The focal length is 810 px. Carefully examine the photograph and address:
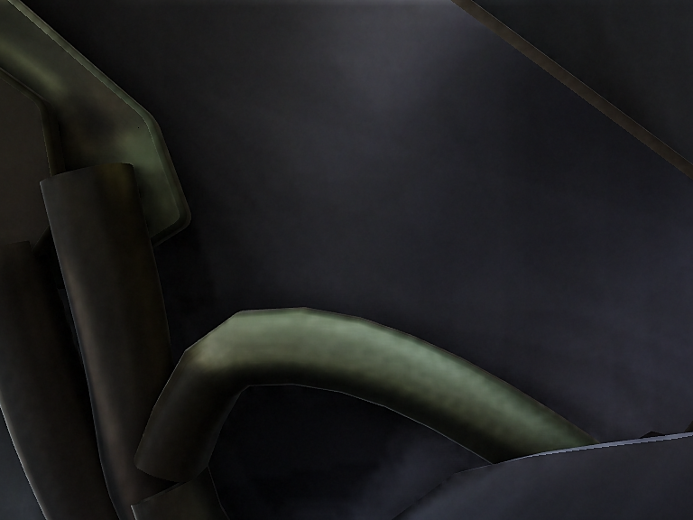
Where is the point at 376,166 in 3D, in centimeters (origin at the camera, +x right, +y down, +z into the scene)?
(0.4, -1.1, 9.6)

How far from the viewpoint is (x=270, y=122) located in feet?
0.316

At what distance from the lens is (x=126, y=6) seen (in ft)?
0.314

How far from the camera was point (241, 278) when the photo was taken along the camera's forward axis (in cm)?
9.7

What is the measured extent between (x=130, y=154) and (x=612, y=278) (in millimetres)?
58

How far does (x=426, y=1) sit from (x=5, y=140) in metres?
0.050

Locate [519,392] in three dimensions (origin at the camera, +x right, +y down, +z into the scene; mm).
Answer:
(18, 14, 85)

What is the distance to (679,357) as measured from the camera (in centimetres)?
9.8

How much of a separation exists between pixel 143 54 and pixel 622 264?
6.2cm

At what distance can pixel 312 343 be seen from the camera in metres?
0.082

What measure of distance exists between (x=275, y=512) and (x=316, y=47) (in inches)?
2.22

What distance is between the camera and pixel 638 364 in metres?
0.098

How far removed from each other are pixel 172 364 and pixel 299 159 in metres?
0.028

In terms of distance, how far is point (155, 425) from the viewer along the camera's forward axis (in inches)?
3.26

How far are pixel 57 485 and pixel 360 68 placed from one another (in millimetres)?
57

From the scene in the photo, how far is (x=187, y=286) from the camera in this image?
3.84 inches

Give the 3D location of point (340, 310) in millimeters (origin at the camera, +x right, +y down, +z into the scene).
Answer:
(-1, 6, 98)

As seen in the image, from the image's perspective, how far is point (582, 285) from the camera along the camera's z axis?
0.319 ft
